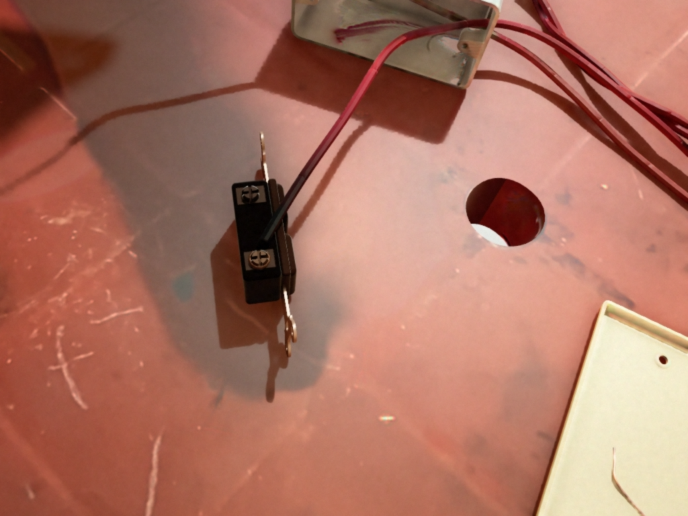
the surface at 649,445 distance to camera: 10.7 in.
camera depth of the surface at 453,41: 14.4 in.
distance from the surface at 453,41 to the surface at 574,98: 3.1 in.
